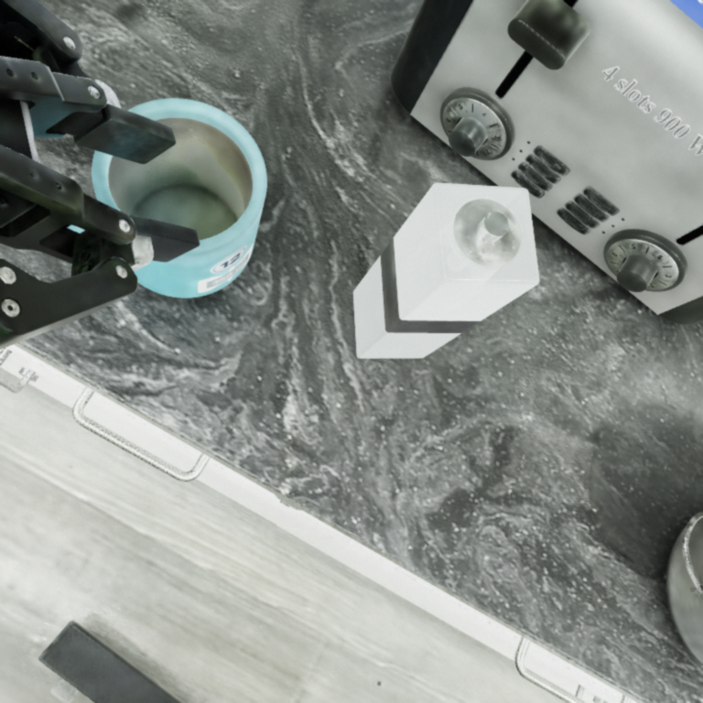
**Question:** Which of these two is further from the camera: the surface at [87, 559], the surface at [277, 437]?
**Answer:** My answer is the surface at [87, 559].

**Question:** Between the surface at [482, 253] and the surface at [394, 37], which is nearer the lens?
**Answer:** The surface at [482, 253], I think.

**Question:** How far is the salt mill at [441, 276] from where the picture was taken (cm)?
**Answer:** Looks like 27.1 cm.

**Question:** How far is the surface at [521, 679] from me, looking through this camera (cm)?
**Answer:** It's about 125.6 cm away.

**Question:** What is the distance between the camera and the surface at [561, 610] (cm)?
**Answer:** That's 40.6 cm.

